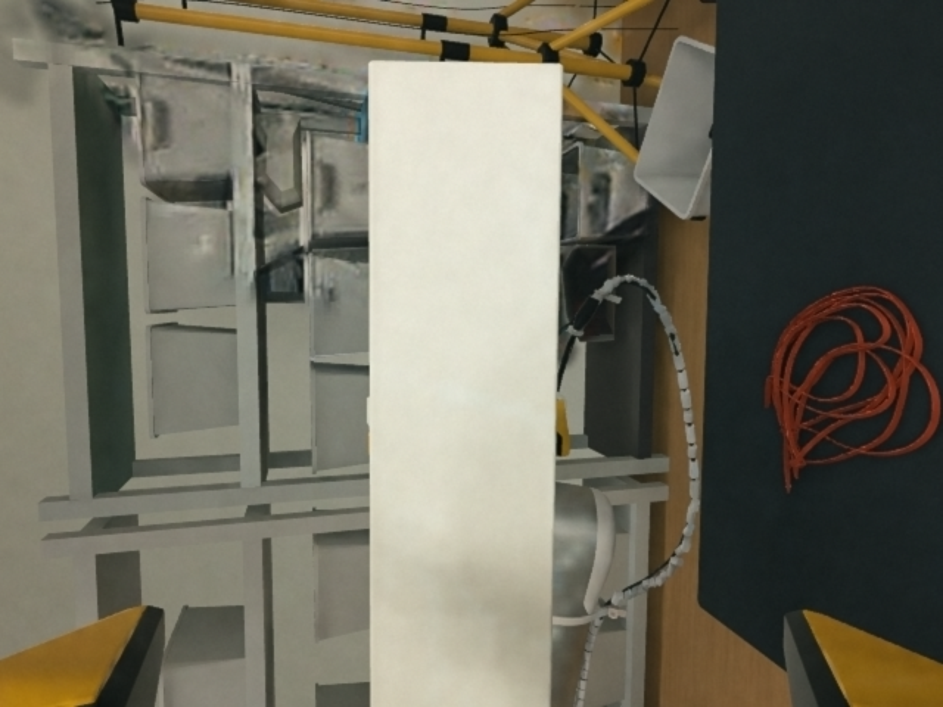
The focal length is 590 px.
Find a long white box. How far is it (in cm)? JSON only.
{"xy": [460, 326], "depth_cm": 18.7}
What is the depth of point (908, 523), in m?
0.453
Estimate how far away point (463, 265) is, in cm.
18.6
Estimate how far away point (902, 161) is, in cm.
45.3
